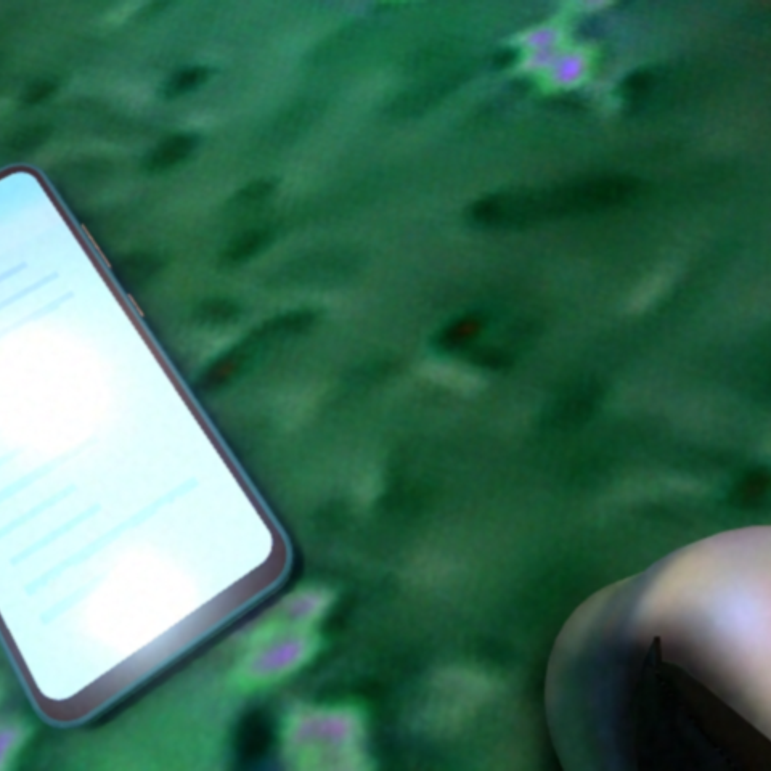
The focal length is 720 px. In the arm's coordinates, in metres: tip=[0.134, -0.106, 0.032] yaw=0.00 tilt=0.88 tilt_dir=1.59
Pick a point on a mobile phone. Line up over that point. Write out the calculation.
Mobile phone: pixel (45, 516)
Where the gripper would land: (323, 677)
Offset right in the image ≈ -0.076 m
Offset up in the image ≈ 0.042 m
Image right, in the arm's axes = (cos(yaw), sin(yaw)) = (cos(0.00), sin(0.00)) = (1.000, 0.000)
Image up, in the arm's axes = (-sin(yaw), cos(yaw)) = (0.000, 1.000)
Move = offset right · image right + offset up · image up = -0.076 · (1.000, 0.000) + 0.042 · (0.000, 1.000) = (-0.076, 0.042) m
Target = tip + move = (0.134, -0.106) + (-0.076, 0.042) = (0.058, -0.064) m
Length of the move = √((-0.076)² + 0.042²) = 0.087 m
Lined up already (within 0.02 m)? 0.087 ≥ 0.02, so no
